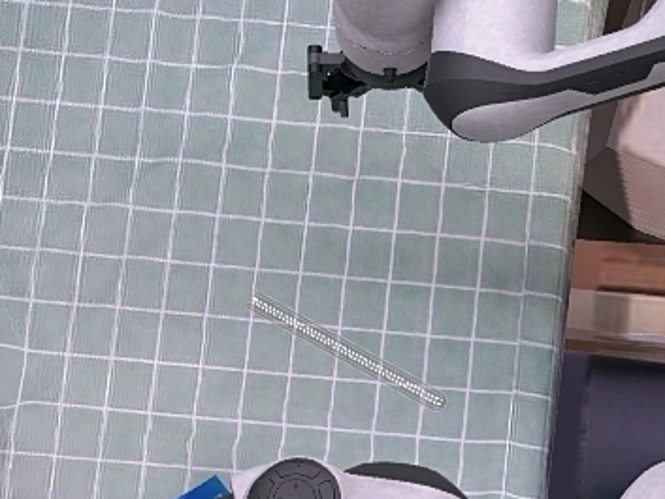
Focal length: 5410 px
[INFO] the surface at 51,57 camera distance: 4.81 m
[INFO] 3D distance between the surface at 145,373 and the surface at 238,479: 0.54 m
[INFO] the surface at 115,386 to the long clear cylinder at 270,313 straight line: 0.15 m
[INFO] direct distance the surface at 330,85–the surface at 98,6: 0.44 m
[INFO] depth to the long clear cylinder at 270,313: 4.70 m
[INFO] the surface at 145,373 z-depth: 4.69 m
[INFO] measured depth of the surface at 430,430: 4.67 m
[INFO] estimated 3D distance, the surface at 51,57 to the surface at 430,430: 0.49 m
